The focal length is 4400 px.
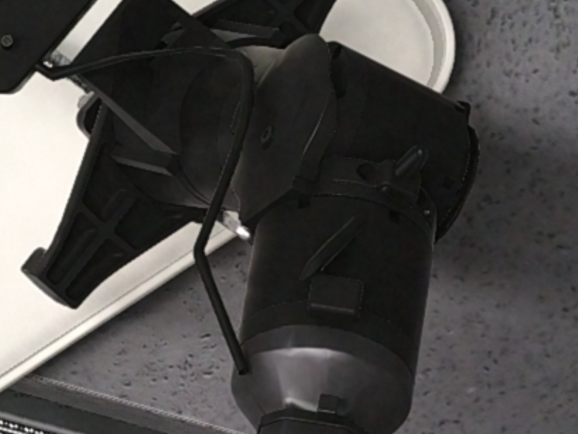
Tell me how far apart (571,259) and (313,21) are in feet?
0.533

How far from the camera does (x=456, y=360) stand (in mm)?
1652

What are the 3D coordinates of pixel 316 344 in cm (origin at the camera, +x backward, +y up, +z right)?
(-134.3, -3.9, 0.8)

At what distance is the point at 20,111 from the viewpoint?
5.461ft

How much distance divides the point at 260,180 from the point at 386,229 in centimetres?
4.8

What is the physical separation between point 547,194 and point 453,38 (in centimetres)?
6.9

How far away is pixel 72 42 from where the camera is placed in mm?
1671

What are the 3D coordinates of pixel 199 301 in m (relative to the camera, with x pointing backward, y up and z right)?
(-1.654, -0.032, -0.033)

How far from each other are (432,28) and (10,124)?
0.164 meters

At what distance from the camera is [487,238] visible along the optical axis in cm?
166.2

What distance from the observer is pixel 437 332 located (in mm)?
1654

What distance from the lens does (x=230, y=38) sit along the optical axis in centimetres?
149.8

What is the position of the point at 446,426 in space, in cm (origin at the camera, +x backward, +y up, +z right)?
(-164.7, -7.8, 5.9)

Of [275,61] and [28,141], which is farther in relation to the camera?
[28,141]

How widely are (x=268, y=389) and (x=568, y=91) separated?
358 mm

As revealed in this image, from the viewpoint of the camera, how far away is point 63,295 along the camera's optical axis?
1535mm

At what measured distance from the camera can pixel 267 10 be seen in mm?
1558

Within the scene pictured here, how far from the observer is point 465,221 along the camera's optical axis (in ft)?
5.457

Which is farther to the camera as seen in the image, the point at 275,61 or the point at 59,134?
the point at 59,134

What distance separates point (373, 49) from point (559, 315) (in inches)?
4.85
